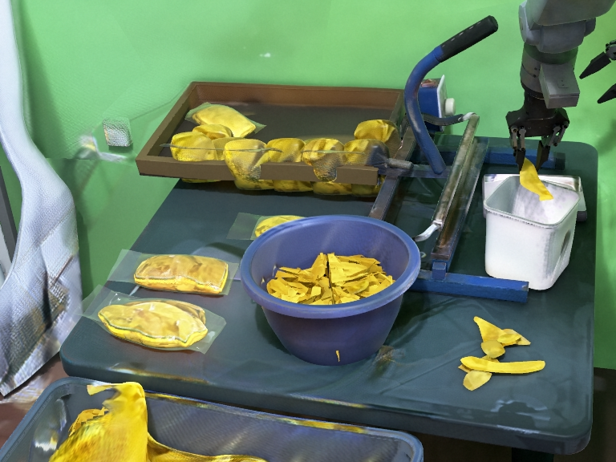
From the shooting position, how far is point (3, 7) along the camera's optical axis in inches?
85.79

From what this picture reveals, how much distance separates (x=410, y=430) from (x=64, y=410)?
55.1 cm

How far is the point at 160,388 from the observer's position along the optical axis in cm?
146.6

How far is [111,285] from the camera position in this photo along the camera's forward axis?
165.2 centimetres

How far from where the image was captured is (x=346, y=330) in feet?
4.506

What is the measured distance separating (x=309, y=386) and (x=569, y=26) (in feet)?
2.038

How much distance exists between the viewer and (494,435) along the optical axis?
132.9cm

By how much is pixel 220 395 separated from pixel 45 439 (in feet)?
0.927

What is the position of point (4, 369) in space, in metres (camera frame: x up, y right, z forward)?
(-0.338, -0.742, 2.350)

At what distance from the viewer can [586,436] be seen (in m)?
1.312

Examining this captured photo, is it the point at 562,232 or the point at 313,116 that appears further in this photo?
the point at 313,116

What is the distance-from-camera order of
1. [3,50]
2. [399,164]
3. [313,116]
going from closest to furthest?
[399,164] → [313,116] → [3,50]

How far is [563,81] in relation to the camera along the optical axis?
1.313 metres

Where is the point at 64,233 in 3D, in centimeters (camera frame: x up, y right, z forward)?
(-0.5, -59.5, 234.9)

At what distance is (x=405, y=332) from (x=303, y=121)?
687 mm

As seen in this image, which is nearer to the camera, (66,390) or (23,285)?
(66,390)

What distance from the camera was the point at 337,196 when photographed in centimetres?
184.5
